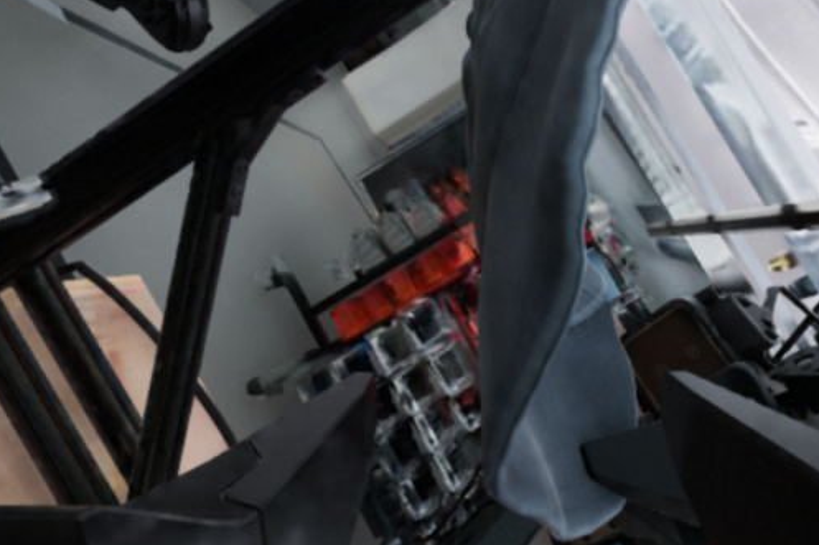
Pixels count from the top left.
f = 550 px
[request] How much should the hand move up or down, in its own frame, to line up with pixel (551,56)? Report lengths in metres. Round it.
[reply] up by 0.07 m
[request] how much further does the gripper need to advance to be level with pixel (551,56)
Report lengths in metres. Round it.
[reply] 0.03 m
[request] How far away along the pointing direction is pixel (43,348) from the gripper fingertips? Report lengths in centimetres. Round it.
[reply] 27 cm
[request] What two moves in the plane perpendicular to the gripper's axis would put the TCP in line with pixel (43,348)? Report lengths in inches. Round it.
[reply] left by 13 in / down by 5 in
